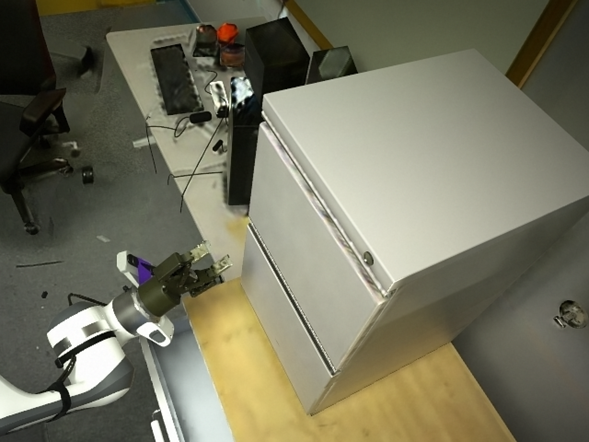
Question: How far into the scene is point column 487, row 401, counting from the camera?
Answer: approximately 1.23 meters

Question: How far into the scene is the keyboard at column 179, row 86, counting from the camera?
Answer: approximately 1.98 meters

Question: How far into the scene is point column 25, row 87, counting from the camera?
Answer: approximately 2.16 meters

